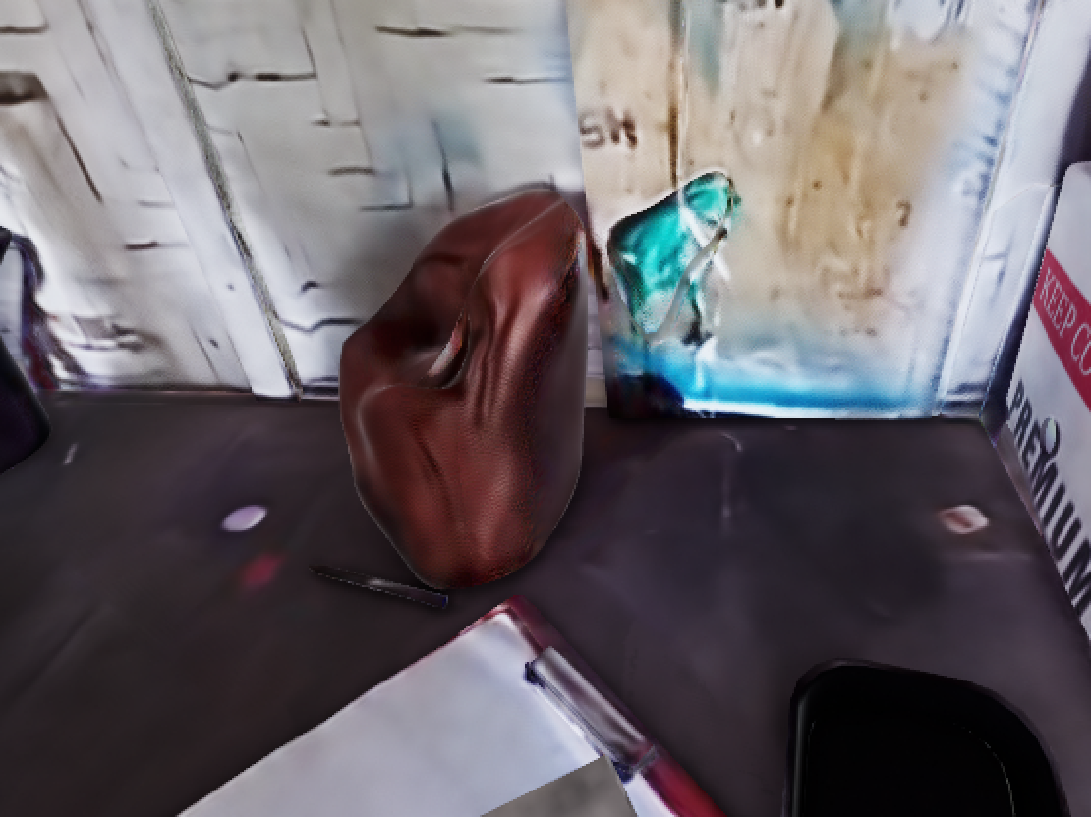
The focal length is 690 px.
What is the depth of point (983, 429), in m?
0.650
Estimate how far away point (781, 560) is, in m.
0.525
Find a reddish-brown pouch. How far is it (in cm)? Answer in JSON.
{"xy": [464, 495], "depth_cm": 47.8}
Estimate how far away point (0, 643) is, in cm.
48.3
